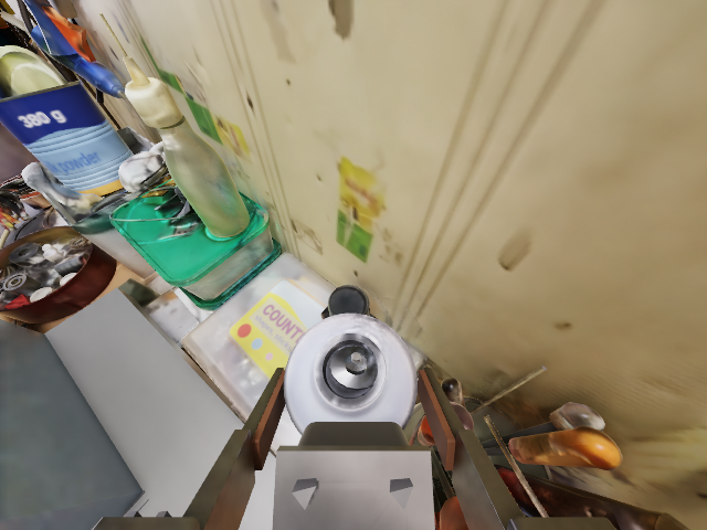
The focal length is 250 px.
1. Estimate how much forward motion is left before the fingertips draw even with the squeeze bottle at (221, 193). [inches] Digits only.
6.2
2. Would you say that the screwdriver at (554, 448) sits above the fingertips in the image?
no
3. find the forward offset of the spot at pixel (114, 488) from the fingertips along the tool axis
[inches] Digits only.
2.1
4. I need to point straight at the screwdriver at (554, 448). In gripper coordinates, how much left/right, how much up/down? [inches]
right: 5.4, down: 2.5
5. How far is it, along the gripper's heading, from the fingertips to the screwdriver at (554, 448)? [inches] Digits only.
0.6
